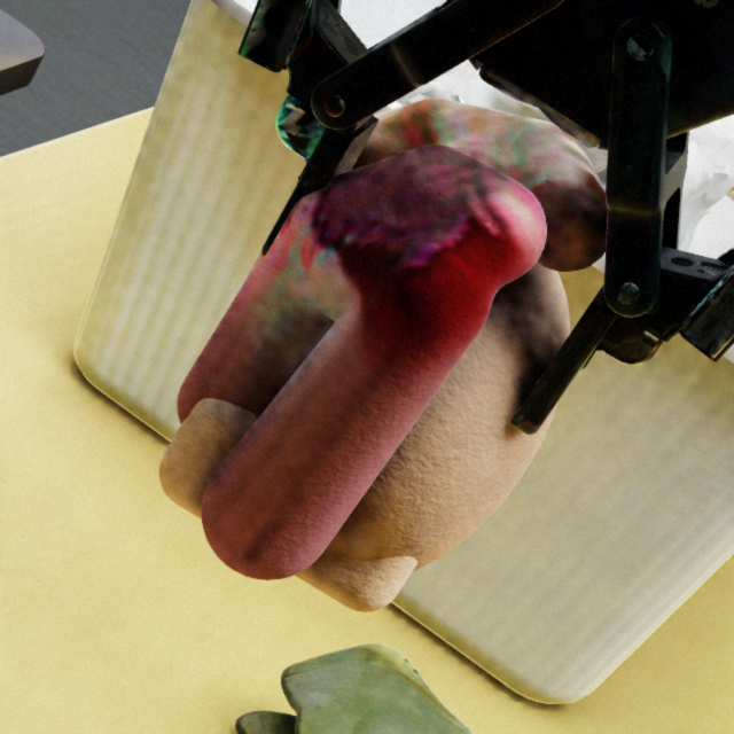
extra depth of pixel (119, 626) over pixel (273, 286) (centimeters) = 26.1
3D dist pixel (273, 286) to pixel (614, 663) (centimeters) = 37.7
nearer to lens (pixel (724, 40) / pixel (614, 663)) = pixel (724, 40)
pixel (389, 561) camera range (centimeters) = 61.6
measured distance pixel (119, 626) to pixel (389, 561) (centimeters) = 26.0
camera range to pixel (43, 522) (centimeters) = 88.6
